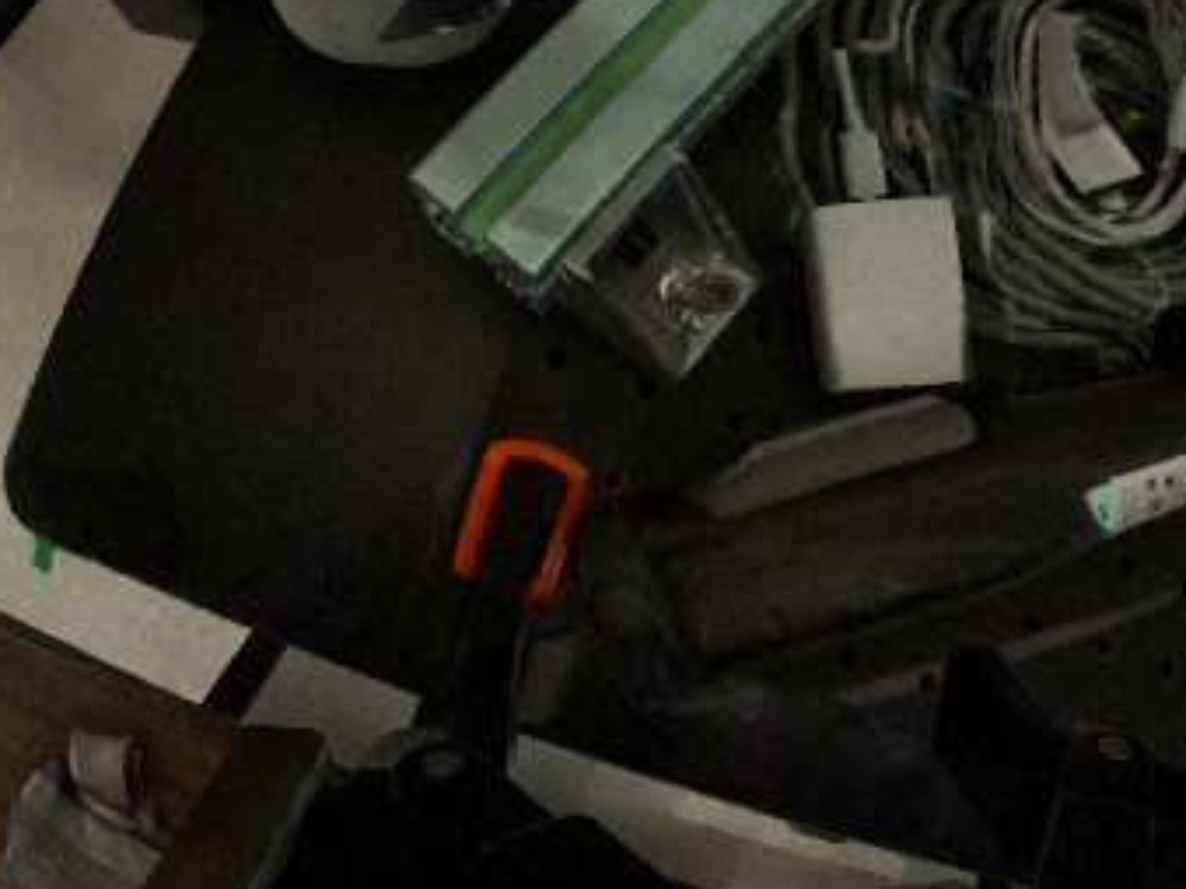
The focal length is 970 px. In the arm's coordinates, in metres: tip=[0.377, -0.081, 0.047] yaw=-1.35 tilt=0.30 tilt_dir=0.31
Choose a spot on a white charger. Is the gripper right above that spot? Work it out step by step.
White charger: pixel (865, 309)
Spot straight below the gripper: (694, 647)
Gap right in the image ≈ 0.044 m
Gap up in the image ≈ 0.080 m
Image right, in the arm's axes = (cos(yaw), sin(yaw)) = (cos(-1.35), sin(-1.35)) = (0.219, -0.976)
Image up, in the arm's axes = (-sin(yaw), cos(yaw)) = (0.976, 0.219)
Move = gap right × image right + gap up × image up = 0.044 × (0.219, -0.976) + 0.080 × (0.976, 0.219) = (0.088, -0.025) m
Goal = tip + move = (0.377, -0.081) + (0.088, -0.025) = (0.465, -0.106) m
Length of the move = √(0.088² + (-0.025)²) = 0.091 m
Lined up (within 0.02 m)? 0.091 ≥ 0.02, so no
